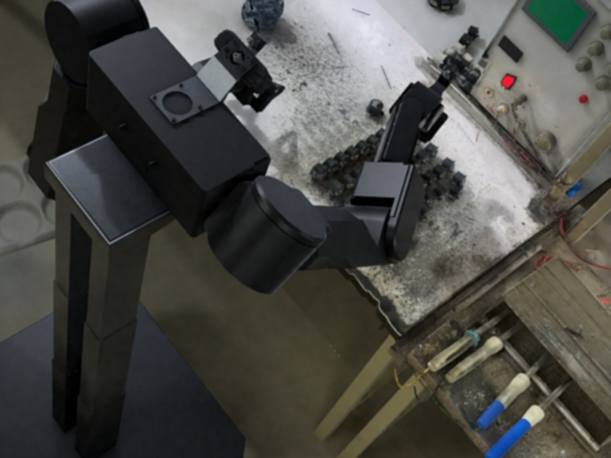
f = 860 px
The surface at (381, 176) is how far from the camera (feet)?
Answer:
4.8 feet
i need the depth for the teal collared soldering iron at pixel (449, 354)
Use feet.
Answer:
5.1 feet
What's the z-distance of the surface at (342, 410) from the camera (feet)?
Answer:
7.3 feet
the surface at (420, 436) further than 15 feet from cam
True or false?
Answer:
false
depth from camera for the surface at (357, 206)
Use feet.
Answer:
4.8 feet
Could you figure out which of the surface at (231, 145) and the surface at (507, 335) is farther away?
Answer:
the surface at (507, 335)
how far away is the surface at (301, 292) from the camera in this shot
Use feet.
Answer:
8.7 feet
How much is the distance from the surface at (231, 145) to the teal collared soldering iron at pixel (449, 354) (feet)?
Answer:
2.2 feet
